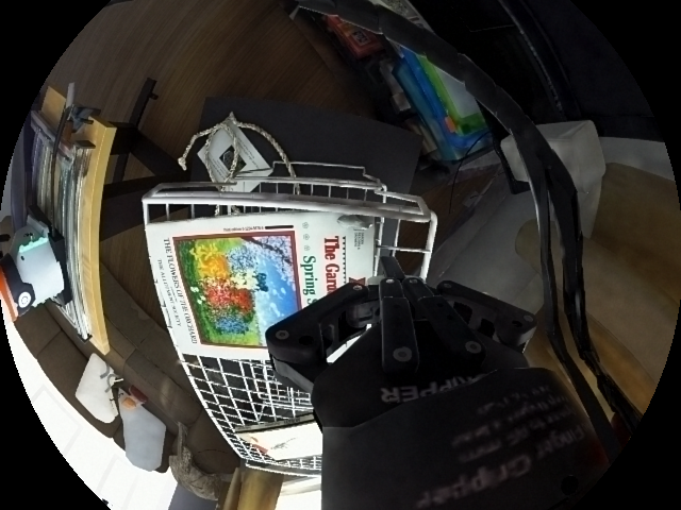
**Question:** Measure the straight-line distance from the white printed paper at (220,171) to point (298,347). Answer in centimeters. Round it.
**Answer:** ~56 centimeters.

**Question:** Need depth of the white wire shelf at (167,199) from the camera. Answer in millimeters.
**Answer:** ~139 millimeters.

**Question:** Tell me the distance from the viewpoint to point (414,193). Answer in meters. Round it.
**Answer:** ~0.96 meters.

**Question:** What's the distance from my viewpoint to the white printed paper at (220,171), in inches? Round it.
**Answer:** ~20 inches.

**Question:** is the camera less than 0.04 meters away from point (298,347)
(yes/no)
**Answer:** No.

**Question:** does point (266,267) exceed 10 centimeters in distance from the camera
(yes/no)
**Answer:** Yes.

